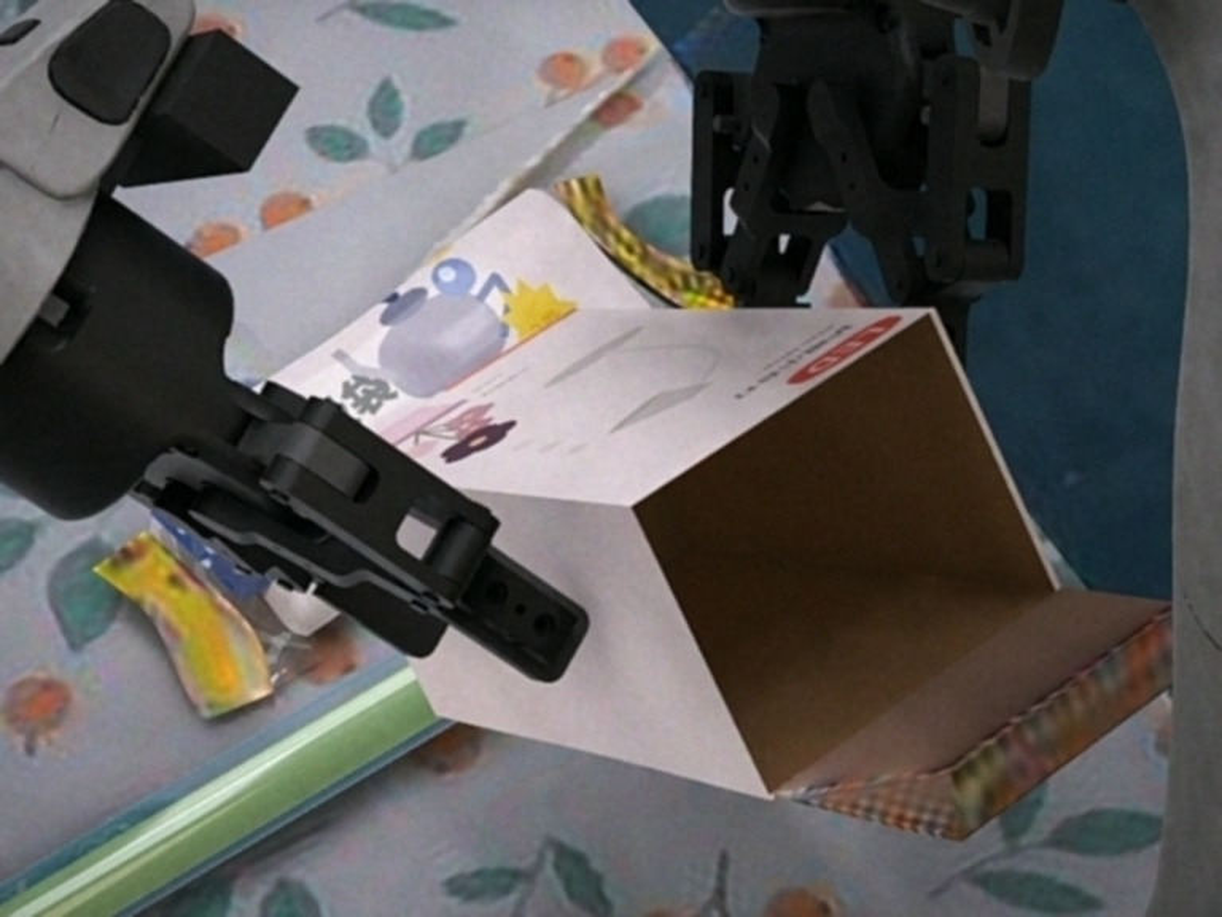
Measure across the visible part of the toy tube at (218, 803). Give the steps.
True span ≈ 2.8 cm
Edge pixels: (198, 768), (244, 847)
Span in pixels = √((244 - 198)² + (847 - 768)²) = 91 px
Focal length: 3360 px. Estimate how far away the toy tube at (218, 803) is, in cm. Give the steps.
Distance = focal length · true span / span in pixels = 3360 · 2.8 / 91 = 103.4 cm
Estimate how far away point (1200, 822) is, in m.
0.49
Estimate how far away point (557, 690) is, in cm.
91.4
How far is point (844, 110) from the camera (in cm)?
91.3
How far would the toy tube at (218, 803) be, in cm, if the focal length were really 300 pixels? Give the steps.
Distance = focal length · true span / span in pixels = 300 · 2.8 / 91 = 9.2 cm
